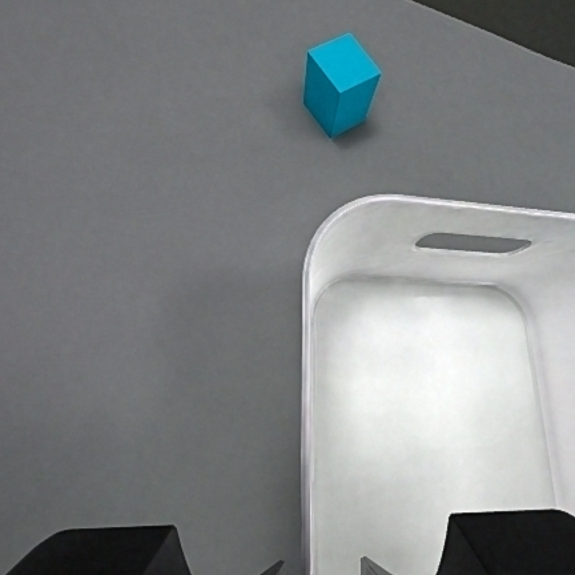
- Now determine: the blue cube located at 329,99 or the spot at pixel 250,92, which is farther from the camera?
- That's the spot at pixel 250,92.
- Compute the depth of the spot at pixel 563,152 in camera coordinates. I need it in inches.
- The camera is 9.5 in from the spot at pixel 563,152.
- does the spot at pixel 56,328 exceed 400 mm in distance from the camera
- No
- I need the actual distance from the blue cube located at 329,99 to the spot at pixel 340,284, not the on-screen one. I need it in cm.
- roughly 13.8 cm
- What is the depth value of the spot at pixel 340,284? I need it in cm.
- Estimated at 19.7 cm.
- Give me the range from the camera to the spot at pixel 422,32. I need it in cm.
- 27.6 cm, roughly.
